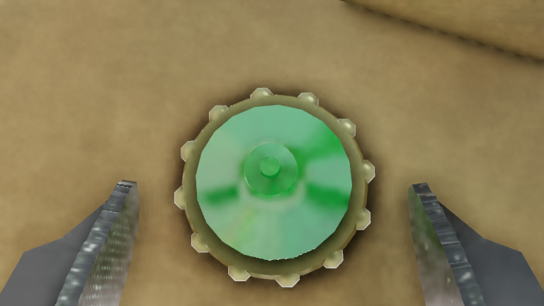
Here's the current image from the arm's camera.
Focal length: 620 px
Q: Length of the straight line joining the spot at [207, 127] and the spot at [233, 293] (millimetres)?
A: 42
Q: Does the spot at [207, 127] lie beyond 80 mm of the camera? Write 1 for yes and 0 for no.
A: 1
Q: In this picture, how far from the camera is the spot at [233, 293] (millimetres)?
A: 154
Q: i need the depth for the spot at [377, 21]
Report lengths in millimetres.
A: 166
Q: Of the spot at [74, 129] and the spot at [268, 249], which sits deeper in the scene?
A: spot at [74, 129]
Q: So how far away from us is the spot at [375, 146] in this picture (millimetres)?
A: 159
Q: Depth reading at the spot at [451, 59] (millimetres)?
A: 163
